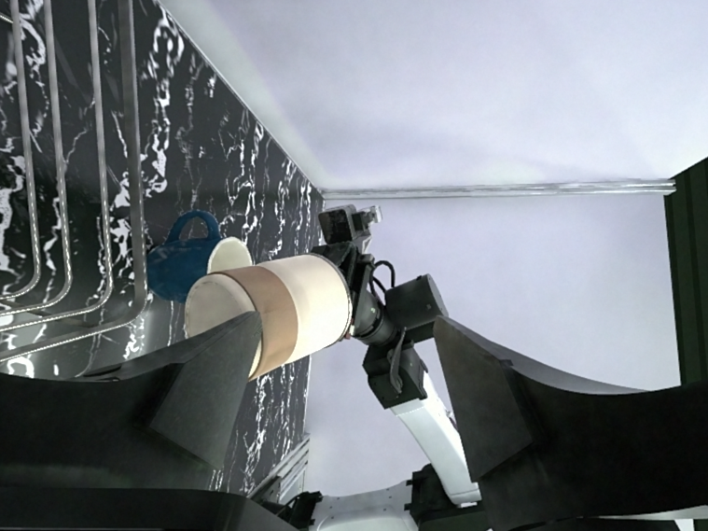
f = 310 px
How far apart, point to point, are the point at (558, 135) and the silver wire dish rack at (46, 343) in cm? Format: JSON
Answer: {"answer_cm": 83.2}
Which is nearest the camera out of the point at (515, 105) and the silver wire dish rack at (46, 343)? Format: JSON
Answer: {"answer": "silver wire dish rack at (46, 343)"}
distance the point at (414, 235) and the point at (340, 181)
Answer in cm. Format: JSON
Answer: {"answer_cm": 28.3}
At what distance from the camera does the point at (573, 457) appear in cm? Format: JSON
Answer: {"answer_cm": 6.3}
Say how far the point at (573, 457) is from the point at (366, 524). Answer in cm. Format: JSON
Answer: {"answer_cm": 57.4}
Next, the distance between the point at (442, 160) and the point at (515, 105). Answer in cm. Format: JSON
Answer: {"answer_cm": 22.9}
i need the depth for the point at (366, 524)
Answer in cm. Format: JSON
Answer: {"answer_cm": 49.4}
